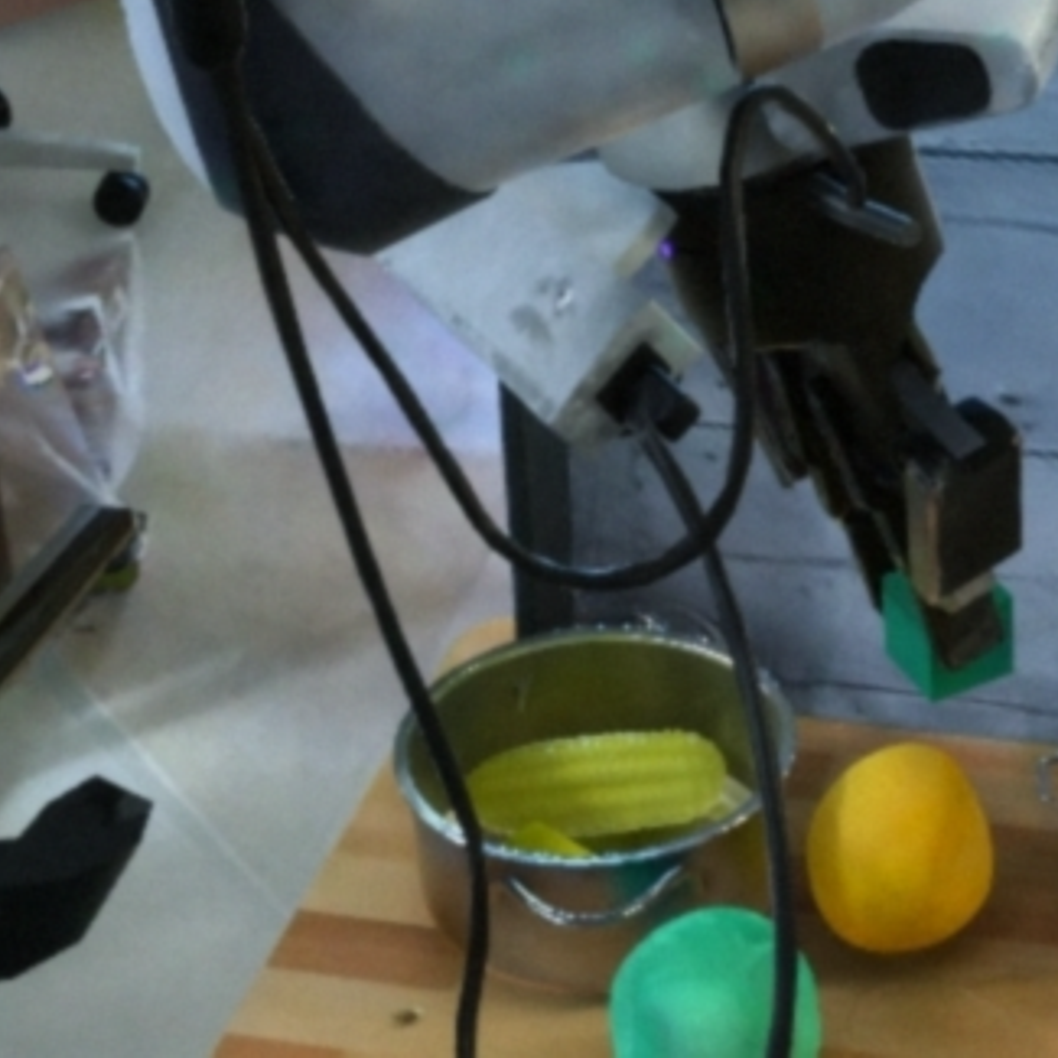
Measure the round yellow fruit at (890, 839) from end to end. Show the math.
Physical size ≈ 6.2 cm
Edges: (853, 765), (941, 940)
Size in the image = √((941 − 853)² + (940 − 765)²) = 196 px
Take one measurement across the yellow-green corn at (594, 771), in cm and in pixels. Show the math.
Physical size ≈ 3.4 cm
Edges: (590, 736), (603, 833)
Size in the image = √((603 − 590)² + (833 − 736)²) = 98 px
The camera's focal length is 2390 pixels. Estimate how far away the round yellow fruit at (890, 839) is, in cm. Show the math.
Distance from the camera = focal length × physical size / size in the image = 2390 × 6.2 / 196 = 75.6 cm
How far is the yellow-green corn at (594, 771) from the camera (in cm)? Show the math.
Distance from the camera = focal length × physical size / size in the image = 2390 × 3.4 / 98 = 82.9 cm
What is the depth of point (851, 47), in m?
0.580
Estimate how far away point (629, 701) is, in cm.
86.5
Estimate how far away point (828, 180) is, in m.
0.606
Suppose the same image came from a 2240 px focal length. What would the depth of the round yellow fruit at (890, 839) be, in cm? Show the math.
Distance from the camera = focal length × physical size / size in the image = 2240 × 6.2 / 196 = 70.9 cm
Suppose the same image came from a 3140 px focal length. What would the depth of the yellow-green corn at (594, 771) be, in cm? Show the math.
Distance from the camera = focal length × physical size / size in the image = 3140 × 3.4 / 98 = 108.9 cm
